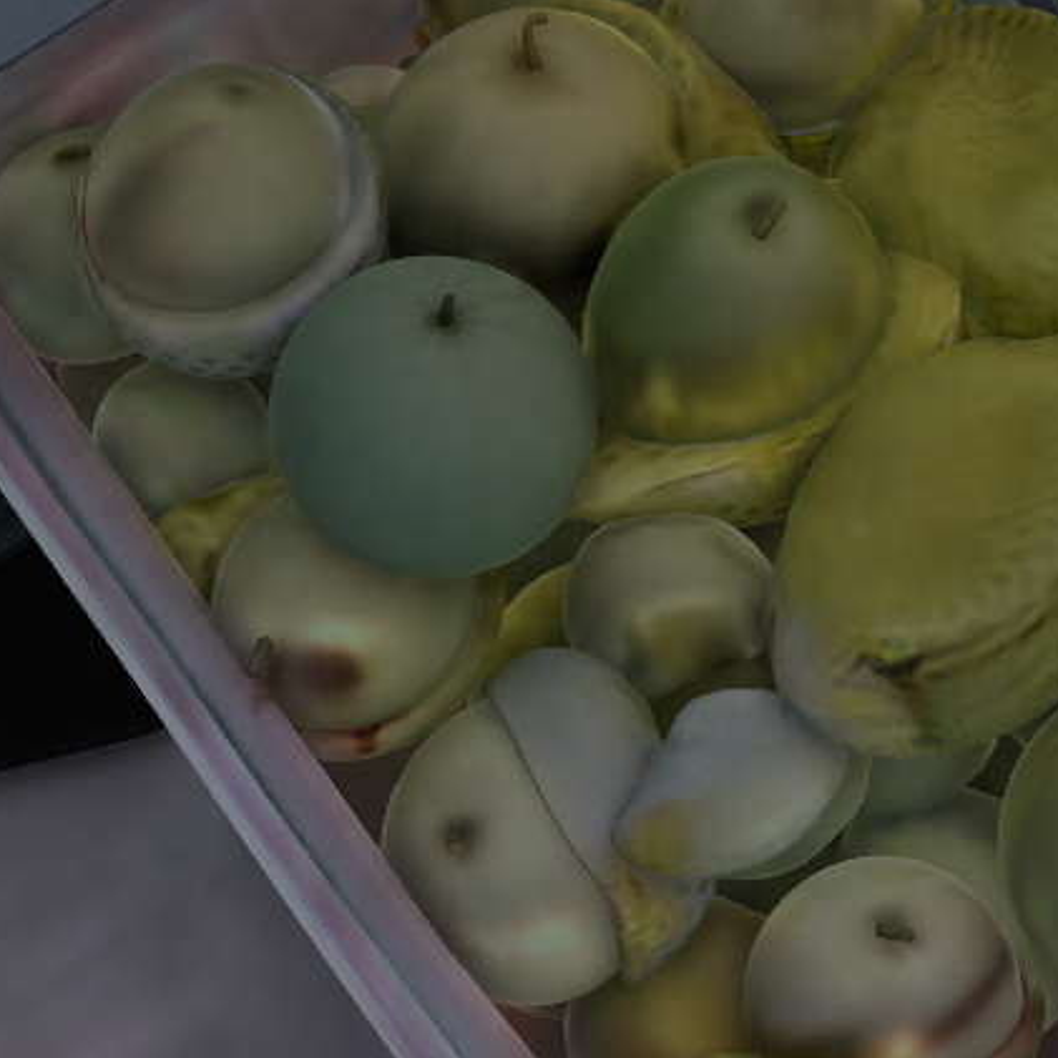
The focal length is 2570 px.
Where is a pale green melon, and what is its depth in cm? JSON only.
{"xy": [393, 373], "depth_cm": 76.5}
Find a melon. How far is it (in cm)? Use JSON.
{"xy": [184, 224], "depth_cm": 81.0}
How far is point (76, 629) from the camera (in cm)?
156.2
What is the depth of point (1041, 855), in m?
0.748
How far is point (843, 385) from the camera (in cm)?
79.3
